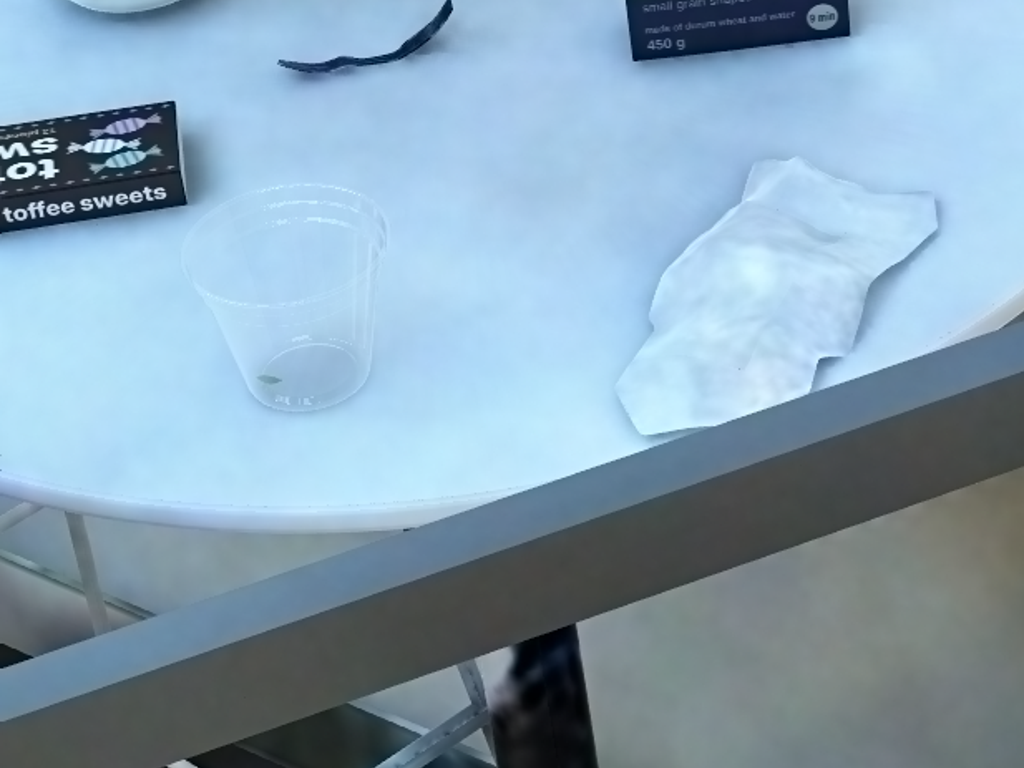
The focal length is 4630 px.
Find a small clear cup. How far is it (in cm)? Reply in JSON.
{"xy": [326, 244], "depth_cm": 210.0}
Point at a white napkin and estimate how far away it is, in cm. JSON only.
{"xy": [726, 317], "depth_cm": 207.2}
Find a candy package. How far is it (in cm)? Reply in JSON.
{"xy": [63, 165], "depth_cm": 222.7}
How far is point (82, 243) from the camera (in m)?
2.207
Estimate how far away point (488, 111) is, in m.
2.263
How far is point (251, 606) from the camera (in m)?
1.293
